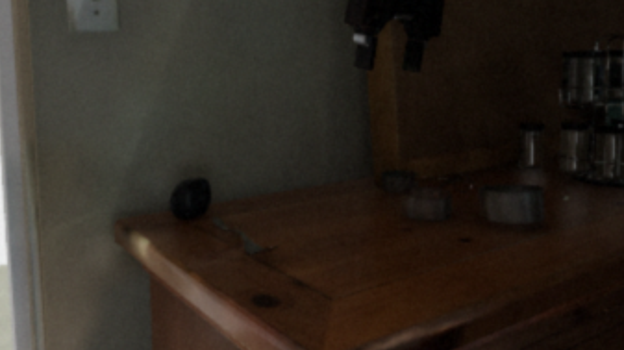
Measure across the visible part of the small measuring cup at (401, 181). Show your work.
Physical span: about 6.0 cm
Edge pixels: (381, 181), (418, 181)
Span in the image = 418 - 381 = 37 px
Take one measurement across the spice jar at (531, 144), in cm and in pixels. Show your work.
Physical span: about 7.3 cm
Edge pixels: (531, 131), (531, 168)
Span in the image = 168 - 131 = 37 px
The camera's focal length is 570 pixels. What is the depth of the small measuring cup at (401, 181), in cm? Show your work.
Depth = focal length * physical span / span in the image = 570 * 6.0 / 37 = 92.4 cm
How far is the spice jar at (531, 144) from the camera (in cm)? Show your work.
Depth = focal length * physical span / span in the image = 570 * 7.3 / 37 = 112.5 cm
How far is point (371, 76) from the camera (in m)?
1.019
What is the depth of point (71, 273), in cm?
86.3
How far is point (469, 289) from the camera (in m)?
0.577
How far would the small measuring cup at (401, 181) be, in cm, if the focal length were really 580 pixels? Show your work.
Depth = focal length * physical span / span in the image = 580 * 6.0 / 37 = 94.1 cm
